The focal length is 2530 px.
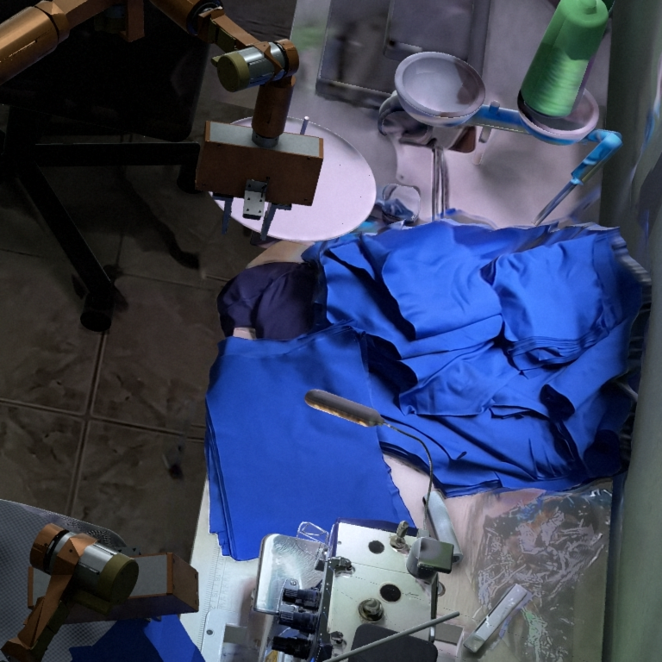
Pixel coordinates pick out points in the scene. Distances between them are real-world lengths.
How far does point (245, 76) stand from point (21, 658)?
1009 mm

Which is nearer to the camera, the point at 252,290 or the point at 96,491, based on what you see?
the point at 252,290

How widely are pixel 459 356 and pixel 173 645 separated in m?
0.854

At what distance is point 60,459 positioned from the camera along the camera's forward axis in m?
4.271

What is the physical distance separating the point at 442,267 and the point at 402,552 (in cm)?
65.1

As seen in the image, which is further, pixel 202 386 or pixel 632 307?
pixel 202 386

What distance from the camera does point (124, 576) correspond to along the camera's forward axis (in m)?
2.386

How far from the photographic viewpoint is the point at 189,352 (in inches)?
176.34

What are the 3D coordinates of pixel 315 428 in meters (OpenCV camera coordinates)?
(-0.020, 0.131, 3.387)

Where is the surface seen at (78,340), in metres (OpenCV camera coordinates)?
(-0.444, 0.016, 4.449)

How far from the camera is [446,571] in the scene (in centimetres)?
293.5

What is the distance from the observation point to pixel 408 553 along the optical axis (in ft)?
9.790

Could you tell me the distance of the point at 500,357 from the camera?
3.499m

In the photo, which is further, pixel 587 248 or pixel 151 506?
pixel 151 506

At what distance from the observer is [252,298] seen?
11.541 feet

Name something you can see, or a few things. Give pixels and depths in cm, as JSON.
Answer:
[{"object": "overlock tension dial", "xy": [306, 623], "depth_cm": 293.7}, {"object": "silver-white strip", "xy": [502, 613], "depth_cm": 324.9}, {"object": "clear plastic bag", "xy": [540, 543], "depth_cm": 333.9}, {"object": "dark cloth", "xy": [284, 294], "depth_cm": 351.7}]

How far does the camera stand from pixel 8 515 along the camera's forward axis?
3451 millimetres

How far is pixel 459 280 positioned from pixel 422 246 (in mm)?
77
